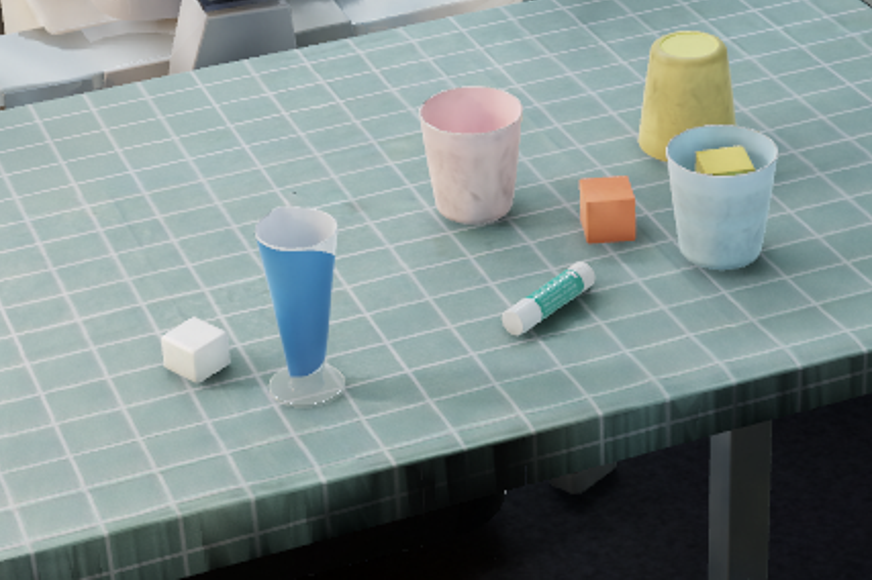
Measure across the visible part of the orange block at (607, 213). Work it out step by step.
True size ~ 4.7 cm
Opposite edges: (607, 178), (607, 243)
Size in the image = 243 - 178 = 65 px
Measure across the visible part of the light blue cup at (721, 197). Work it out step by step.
True size ~ 10.3 cm
Opposite edges: (721, 125), (721, 269)
Size in the image = 269 - 125 = 144 px
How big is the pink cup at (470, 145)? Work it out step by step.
True size ~ 10.4 cm
Opposite edges: (470, 85), (470, 224)
Size in the image = 224 - 85 = 139 px
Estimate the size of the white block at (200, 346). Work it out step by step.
True size ~ 4.8 cm
Opposite edges: (167, 368), (225, 331)
Size in the image = sqrt((225 - 167)**2 + (368 - 331)**2) = 69 px
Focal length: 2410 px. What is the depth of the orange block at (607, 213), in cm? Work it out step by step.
Depth = focal length * true size / size in the image = 2410 * 4.7 / 65 = 174.3 cm
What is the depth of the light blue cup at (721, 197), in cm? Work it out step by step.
Depth = focal length * true size / size in the image = 2410 * 10.3 / 144 = 172.4 cm
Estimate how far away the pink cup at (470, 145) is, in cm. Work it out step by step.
Depth = focal length * true size / size in the image = 2410 * 10.4 / 139 = 180.3 cm
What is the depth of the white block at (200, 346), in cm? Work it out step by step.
Depth = focal length * true size / size in the image = 2410 * 4.8 / 69 = 167.7 cm
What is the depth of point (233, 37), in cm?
214.8
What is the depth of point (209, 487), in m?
1.51
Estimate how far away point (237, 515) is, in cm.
150.4
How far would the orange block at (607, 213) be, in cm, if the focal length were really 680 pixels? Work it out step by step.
Depth = focal length * true size / size in the image = 680 * 4.7 / 65 = 49.2 cm
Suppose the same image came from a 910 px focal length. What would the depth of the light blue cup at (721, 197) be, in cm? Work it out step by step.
Depth = focal length * true size / size in the image = 910 * 10.3 / 144 = 65.1 cm
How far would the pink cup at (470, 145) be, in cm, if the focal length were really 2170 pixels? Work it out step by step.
Depth = focal length * true size / size in the image = 2170 * 10.4 / 139 = 162.4 cm
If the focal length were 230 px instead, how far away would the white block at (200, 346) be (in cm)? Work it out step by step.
Depth = focal length * true size / size in the image = 230 * 4.8 / 69 = 16.0 cm
